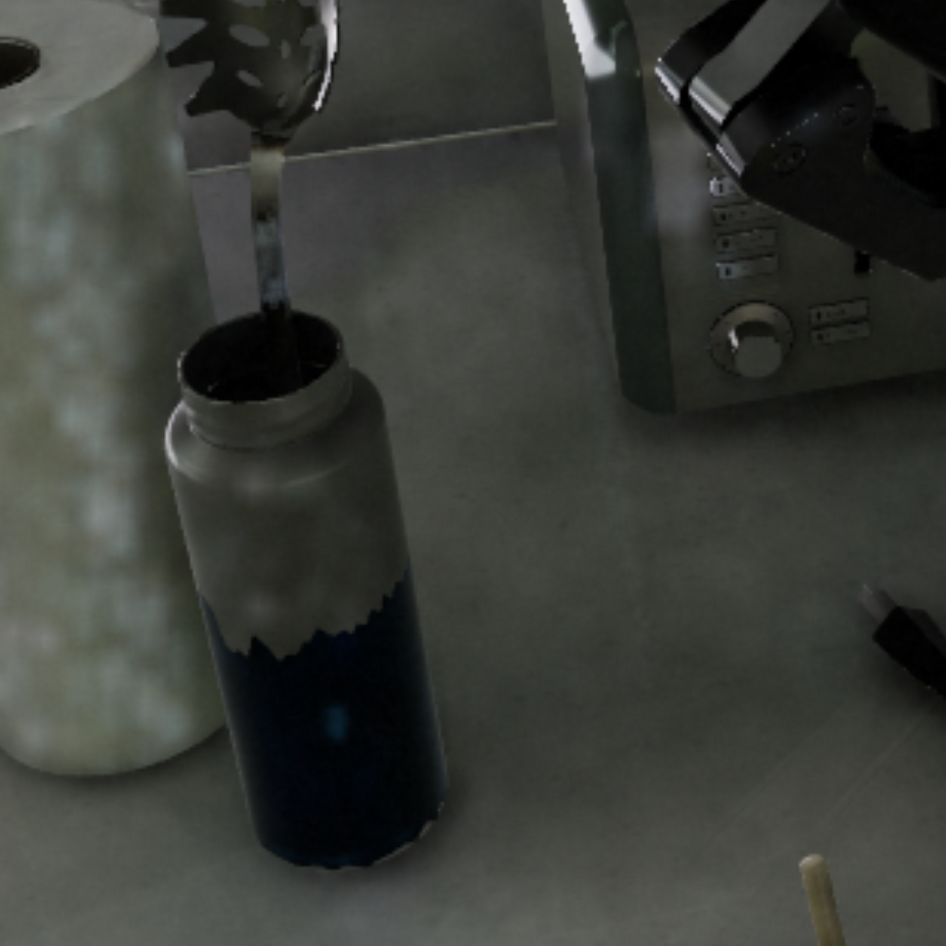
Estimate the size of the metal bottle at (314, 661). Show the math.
Real span ≈ 20.6 cm
Opposite edges: (255, 312), (350, 868)
Apparent span = √((350 − 255)² + (868 − 312)²) = 564 px
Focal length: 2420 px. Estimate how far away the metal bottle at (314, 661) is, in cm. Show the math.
Distance from the camera = focal length × real span / apparent span = 2420 × 20.6 / 564 = 88.4 cm
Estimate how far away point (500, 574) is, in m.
1.004
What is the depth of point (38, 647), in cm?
88.2
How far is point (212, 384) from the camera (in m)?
0.817
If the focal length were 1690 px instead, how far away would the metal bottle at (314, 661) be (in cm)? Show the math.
Distance from the camera = focal length × real span / apparent span = 1690 × 20.6 / 564 = 61.7 cm
